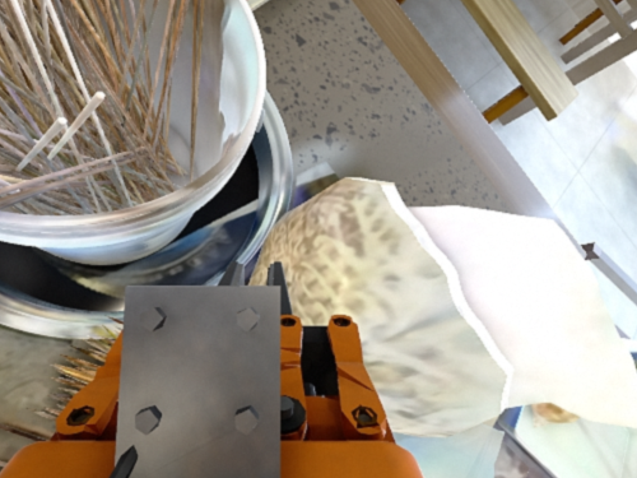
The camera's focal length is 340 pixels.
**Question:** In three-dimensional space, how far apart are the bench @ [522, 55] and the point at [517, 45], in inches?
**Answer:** 1.9 inches

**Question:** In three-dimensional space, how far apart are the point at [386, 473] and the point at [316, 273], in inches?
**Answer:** 8.9 inches

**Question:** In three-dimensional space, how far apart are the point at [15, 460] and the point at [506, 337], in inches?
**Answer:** 17.3 inches

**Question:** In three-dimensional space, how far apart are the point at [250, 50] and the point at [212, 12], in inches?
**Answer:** 2.4 inches

